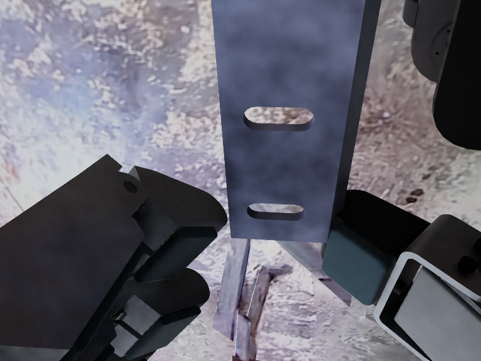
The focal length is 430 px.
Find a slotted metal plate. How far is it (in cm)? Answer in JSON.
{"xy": [278, 69], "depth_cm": 9.0}
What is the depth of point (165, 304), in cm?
13.1
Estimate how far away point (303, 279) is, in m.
1.54
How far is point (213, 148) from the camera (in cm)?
116.4
